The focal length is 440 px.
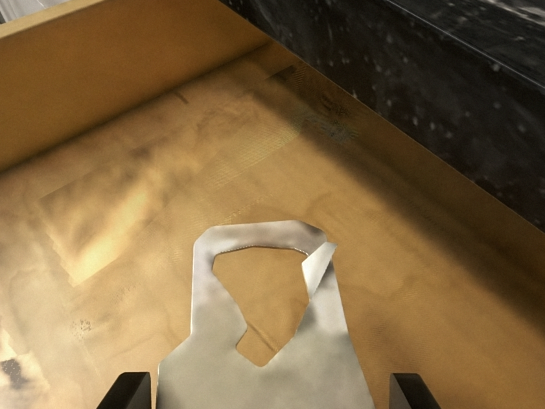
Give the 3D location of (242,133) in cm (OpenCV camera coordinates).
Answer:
(-2.0, -4.9, 30.0)

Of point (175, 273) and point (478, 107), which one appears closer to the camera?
point (478, 107)

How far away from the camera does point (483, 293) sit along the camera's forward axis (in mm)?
237

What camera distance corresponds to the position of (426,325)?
226 millimetres

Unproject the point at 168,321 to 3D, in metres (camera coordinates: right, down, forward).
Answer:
(-0.052, 0.059, 0.224)

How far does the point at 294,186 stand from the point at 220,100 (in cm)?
9.3

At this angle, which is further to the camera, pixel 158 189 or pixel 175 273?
pixel 158 189

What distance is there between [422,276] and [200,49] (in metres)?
0.22

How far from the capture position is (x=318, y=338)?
0.13m

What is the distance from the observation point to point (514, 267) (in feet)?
0.81

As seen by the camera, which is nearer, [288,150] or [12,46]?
[12,46]

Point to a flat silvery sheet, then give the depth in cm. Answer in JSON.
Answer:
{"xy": [255, 400], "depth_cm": 11.4}

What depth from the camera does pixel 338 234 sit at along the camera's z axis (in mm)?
255

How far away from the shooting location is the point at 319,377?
0.392ft

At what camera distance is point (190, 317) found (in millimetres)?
225

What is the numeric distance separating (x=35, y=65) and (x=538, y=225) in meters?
0.25

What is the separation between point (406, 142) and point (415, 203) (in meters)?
0.05

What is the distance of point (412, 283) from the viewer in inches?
9.41
